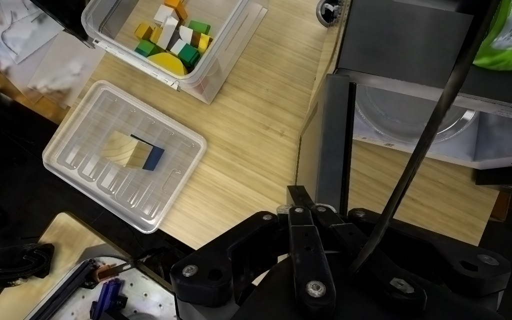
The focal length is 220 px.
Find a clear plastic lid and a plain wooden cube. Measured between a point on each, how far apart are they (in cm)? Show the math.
Clear plastic lid: pixel (115, 191), depth ≈ 49.0 cm
Plain wooden cube: pixel (134, 155), depth ≈ 39.6 cm
Difference across the image ≈ 12.1 cm
Depth difference = 49.0 - 39.6 = 9.4 cm
Distance = √(difference across the image² + depth difference²) = √(12.1² + 9.4²) = 15.3 cm
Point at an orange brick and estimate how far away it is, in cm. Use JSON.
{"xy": [180, 14], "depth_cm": 51.2}
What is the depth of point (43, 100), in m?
0.720
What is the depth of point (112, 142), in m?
0.392
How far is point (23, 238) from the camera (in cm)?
55.7
